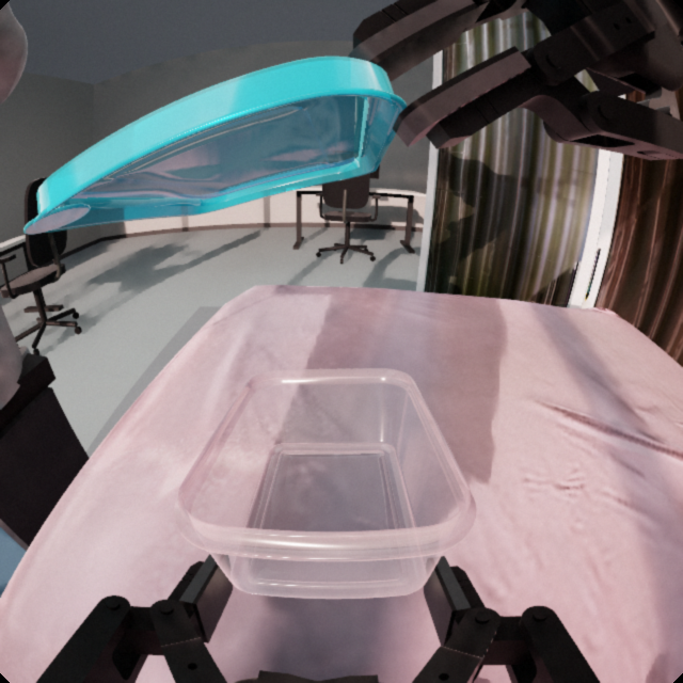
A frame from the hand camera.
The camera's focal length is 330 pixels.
- Need to know how much deeper the clear plastic container at (356, 507) is than the turquoise-rimmed lid at (247, 148). Answer in inches.
- It's 2.5 in deeper.
- Need to know how much deeper the spot at (445, 603) is than the spot at (549, 617). Answer in inches.
- It's 0.9 in deeper.
- Need to know how much deeper the spot at (435, 605) is than the spot at (451, 84). Answer in inches.
- It's 1.5 in deeper.
- Need to know how much deeper the spot at (2, 483) is than the spot at (540, 612). Answer in inches.
- It's 4.0 in deeper.
